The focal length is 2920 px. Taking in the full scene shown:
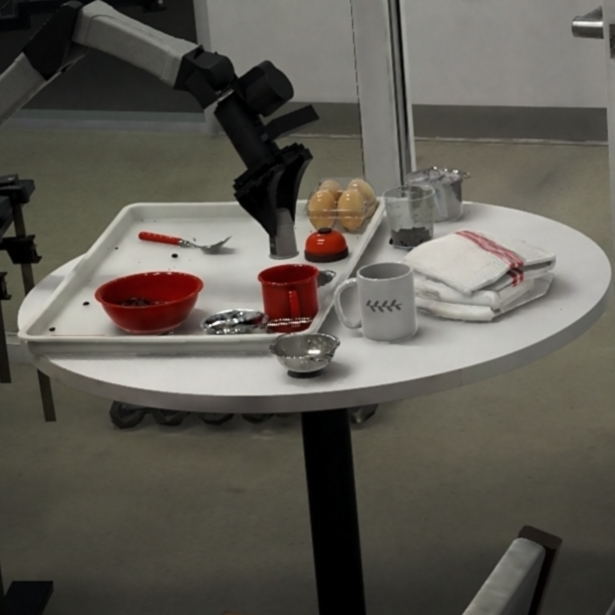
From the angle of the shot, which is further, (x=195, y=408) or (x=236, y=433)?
(x=236, y=433)

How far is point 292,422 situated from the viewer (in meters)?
5.919

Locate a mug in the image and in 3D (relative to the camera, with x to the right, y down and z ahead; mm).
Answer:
[393, 305], at (124, -3, 4197)

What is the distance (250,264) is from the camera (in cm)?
459.5

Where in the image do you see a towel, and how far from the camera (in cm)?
(473, 253), 432.2 cm

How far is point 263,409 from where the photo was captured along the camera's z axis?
406.4 cm

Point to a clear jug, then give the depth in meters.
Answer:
[402, 218], 4.589 meters

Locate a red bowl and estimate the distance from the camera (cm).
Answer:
[175, 287], 440.6 cm

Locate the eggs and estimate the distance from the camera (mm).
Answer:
(335, 204), 4680 mm

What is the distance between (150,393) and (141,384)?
0.092 ft

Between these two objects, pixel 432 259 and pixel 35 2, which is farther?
pixel 35 2

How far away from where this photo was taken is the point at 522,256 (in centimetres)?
432.3

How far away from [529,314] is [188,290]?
0.518 m

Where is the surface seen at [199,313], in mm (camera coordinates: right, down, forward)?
(-163, 9, 4393)

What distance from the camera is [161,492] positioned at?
563.1cm

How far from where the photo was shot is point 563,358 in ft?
20.158

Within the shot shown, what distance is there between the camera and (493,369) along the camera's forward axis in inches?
162.20

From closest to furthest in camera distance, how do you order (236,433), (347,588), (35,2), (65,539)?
(347,588) → (35,2) → (65,539) → (236,433)

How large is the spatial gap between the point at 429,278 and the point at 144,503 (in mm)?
1416

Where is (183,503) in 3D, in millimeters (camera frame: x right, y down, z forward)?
(-238, 374, 5571)

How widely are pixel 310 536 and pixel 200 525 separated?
0.225 metres

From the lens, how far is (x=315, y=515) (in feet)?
15.018
